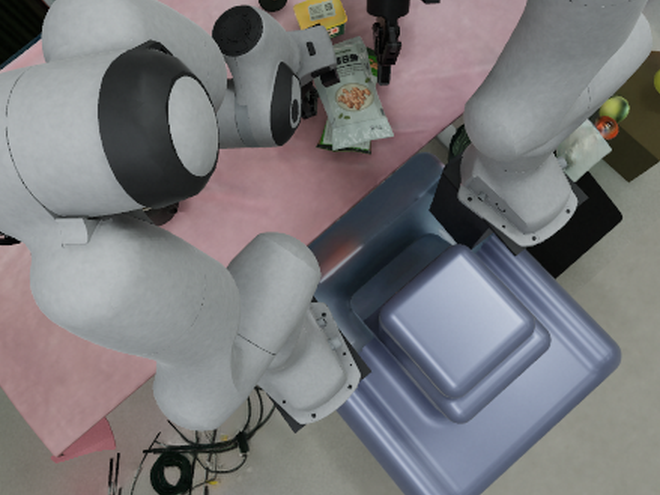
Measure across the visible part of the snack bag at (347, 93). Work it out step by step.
True span ≈ 10.6 cm
Edge pixels: (322, 100), (375, 86)
Span in pixels = √((375 − 322)² + (100 − 86)²) = 55 px
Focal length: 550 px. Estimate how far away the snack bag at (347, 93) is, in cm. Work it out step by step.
Depth = focal length × true span ÷ span in pixels = 550 × 10.6 ÷ 55 = 106.0 cm
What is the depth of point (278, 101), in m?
0.717
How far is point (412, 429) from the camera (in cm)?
127.7
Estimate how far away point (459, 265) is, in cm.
96.0
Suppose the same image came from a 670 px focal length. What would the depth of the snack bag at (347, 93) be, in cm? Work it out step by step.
Depth = focal length × true span ÷ span in pixels = 670 × 10.6 ÷ 55 = 129.1 cm
